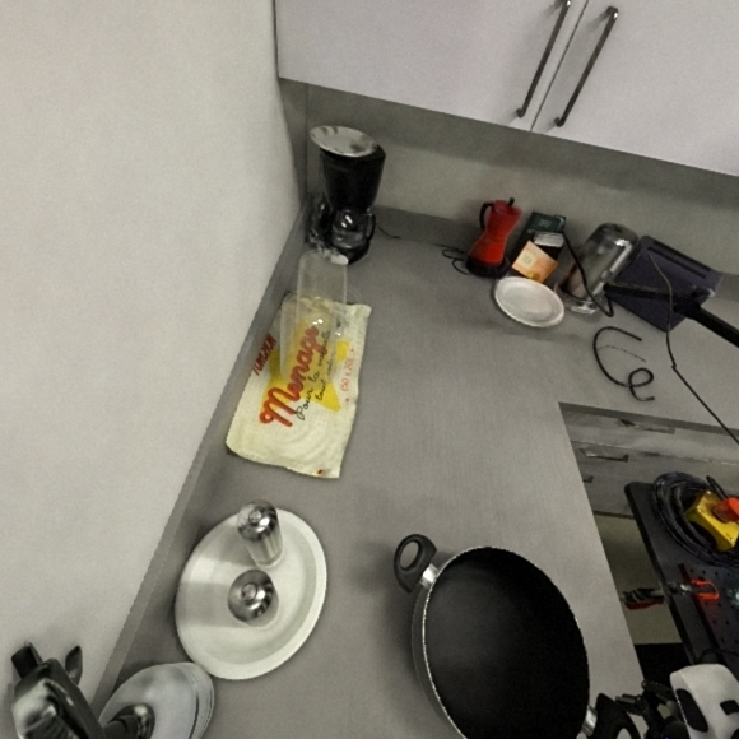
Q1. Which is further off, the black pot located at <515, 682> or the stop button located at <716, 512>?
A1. stop button

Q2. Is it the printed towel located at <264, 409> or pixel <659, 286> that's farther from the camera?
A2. pixel <659, 286>

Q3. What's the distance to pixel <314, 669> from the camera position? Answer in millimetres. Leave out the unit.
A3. 552

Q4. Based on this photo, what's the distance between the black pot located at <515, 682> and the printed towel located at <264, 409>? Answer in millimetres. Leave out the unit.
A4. 649

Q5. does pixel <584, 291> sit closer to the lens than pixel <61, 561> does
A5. nope

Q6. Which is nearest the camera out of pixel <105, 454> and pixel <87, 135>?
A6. pixel <87, 135>

